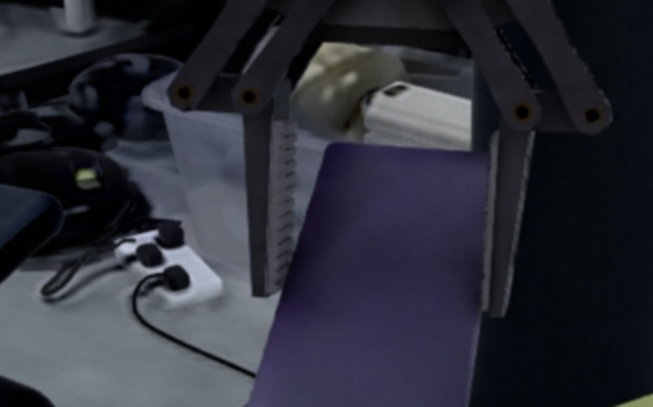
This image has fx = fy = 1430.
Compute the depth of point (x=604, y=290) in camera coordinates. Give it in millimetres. Roughly 984 millimetres.
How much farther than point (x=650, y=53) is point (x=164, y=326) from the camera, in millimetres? Roughly 1089 millimetres.
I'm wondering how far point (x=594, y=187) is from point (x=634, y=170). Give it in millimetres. Roughly 28 millimetres.
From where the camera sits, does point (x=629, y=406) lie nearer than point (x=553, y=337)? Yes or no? Yes.
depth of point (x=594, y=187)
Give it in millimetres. Roughly 949 millimetres.
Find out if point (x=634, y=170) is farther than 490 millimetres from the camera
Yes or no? Yes.
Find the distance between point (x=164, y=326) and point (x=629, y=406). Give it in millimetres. Roughly 1509 millimetres.
